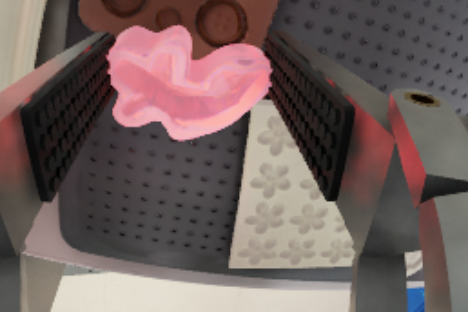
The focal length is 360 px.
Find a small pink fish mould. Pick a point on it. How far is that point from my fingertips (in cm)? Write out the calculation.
Where the fingertips would meet: pixel (190, 58), depth ≈ 13.0 cm
Small pink fish mould: pixel (175, 98), depth ≈ 13.3 cm
Forward = object depth - fingertip depth = 13.3 - 13.0 = 0.3 cm
Right of the fingertips ≈ -0.6 cm
Down from the fingertips ≈ 1.5 cm
Distance = sqrt(forward^2 + right^2 + down^2) = sqrt(0.3^2 + (-0.6)^2 + 1.5^2) = 1.6 cm
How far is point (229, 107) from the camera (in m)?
0.120
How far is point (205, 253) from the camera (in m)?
0.279
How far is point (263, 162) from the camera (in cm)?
22.9
